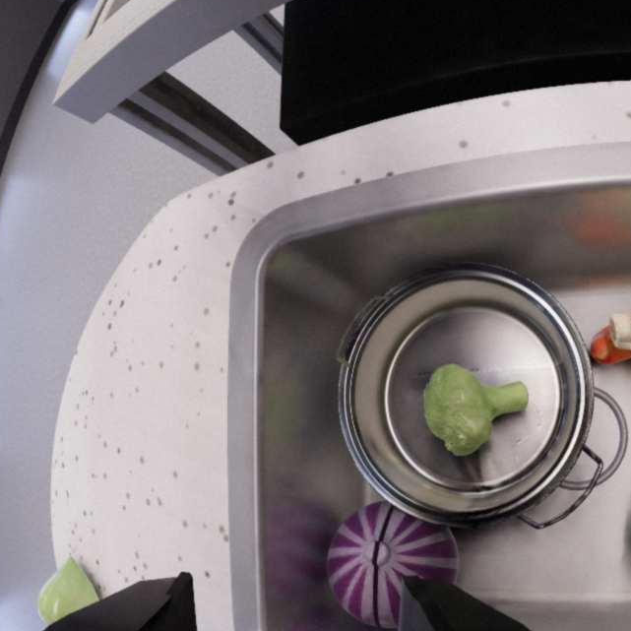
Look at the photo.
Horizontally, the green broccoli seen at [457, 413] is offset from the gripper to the right.
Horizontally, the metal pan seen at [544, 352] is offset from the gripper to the right.
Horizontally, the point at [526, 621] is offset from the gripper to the right.
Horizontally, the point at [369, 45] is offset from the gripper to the right.
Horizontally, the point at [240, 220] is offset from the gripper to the left.
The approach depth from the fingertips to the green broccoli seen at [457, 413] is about 52 millimeters.
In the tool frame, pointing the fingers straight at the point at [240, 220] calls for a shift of 25 millimeters to the left and 129 millimeters up.
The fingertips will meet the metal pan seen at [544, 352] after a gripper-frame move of 102 millimeters to the right, 74 millimeters up and 63 millimeters forward.
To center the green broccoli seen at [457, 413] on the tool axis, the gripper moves 56 millimeters to the right and 50 millimeters up.
